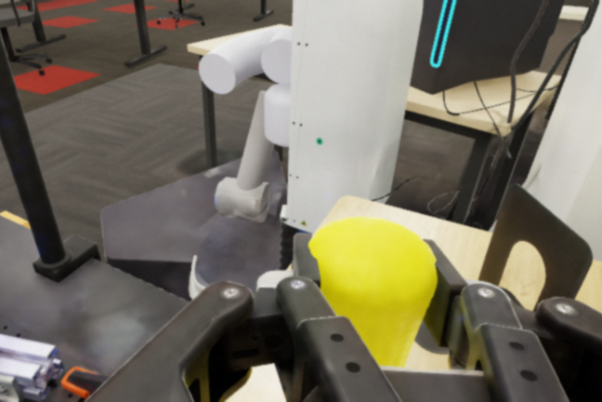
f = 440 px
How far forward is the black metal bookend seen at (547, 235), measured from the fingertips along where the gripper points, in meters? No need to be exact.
0.23

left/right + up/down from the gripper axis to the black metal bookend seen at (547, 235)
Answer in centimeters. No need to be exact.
right 21, down 9

